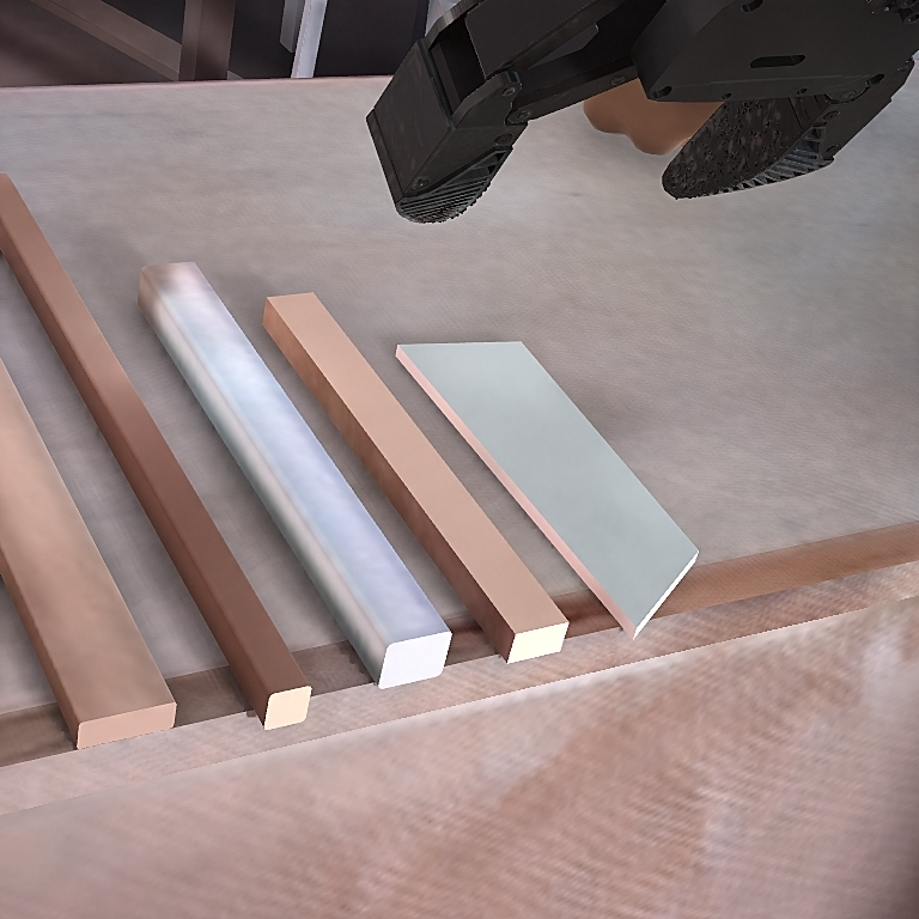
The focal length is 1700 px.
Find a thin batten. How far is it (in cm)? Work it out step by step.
Position in the image: (28, 244)
Edges: (119, 465), (165, 439)
Size in the image = √((165 - 119)² + (465 - 439)²) = 53 px
Actual size ≈ 1.8 cm
Distance from the camera = focal length × actual size / size in the image = 1700 × 1.8 / 53 = 57.7 cm
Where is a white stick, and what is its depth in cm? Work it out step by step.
Position in the image: (251, 426)
Edges: (256, 493), (324, 450)
Size in the image = √((324 - 256)² + (493 - 450)²) = 80 px
Actual size ≈ 2.6 cm
Distance from the camera = focal length × actual size / size in the image = 1700 × 2.6 / 80 = 55.2 cm
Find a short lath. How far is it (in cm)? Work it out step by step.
Position in the image: (350, 407)
Edges: (385, 495), (439, 454)
Size in the image = √((439 - 385)² + (495 - 454)²) = 68 px
Actual size ≈ 2.3 cm
Distance from the camera = focal length × actual size / size in the image = 1700 × 2.3 / 68 = 57.5 cm
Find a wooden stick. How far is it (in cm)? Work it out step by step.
Position in the image: (54, 609)
Edges: (5, 583), (93, 539)
Size in the image = √((93 - 5)² + (583 - 539)²) = 98 px
Actual size ≈ 2.9 cm
Distance from the camera = focal length × actual size / size in the image = 1700 × 2.9 / 98 = 50.3 cm
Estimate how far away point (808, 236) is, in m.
0.78
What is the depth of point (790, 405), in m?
0.66
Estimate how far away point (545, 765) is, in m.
0.56
